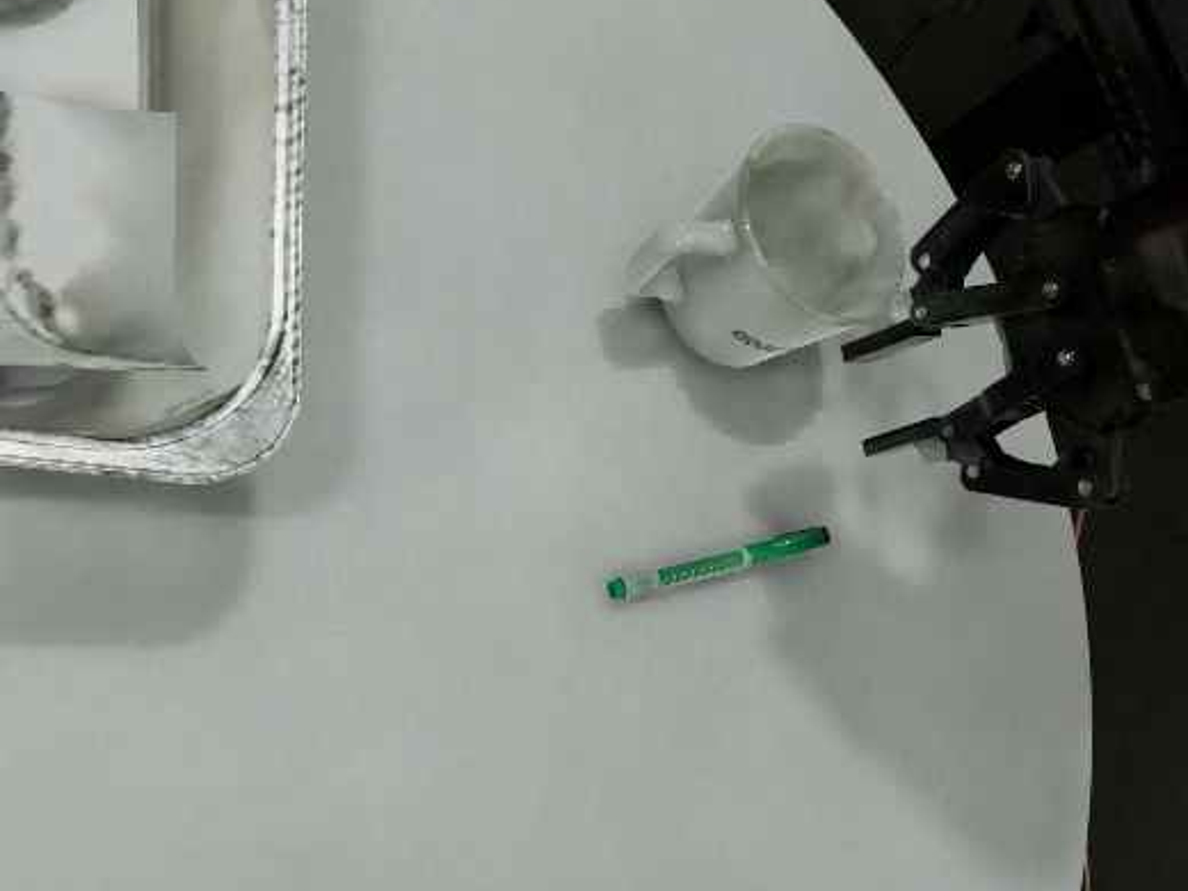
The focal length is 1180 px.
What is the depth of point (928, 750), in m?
0.640
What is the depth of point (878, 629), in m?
0.633
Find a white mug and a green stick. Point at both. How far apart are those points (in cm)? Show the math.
White mug: pixel (812, 275), depth ≈ 59.9 cm
Green stick: pixel (659, 581), depth ≈ 54.7 cm
Gap across the image ≈ 17.3 cm
Depth gap = 59.9 − 54.7 = 5.2 cm
Distance = √(gap across the image² + depth gap²) = √(17.3² + 5.2²) = 18.1 cm
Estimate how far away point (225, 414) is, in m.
0.369
